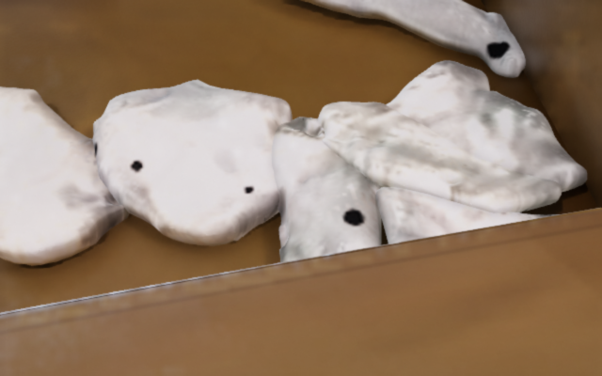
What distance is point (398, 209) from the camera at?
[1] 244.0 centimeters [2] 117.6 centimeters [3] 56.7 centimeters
3
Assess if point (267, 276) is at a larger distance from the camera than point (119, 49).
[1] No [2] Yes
1
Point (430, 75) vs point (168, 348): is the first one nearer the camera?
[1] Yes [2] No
2
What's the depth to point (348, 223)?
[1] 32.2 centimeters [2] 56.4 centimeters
2
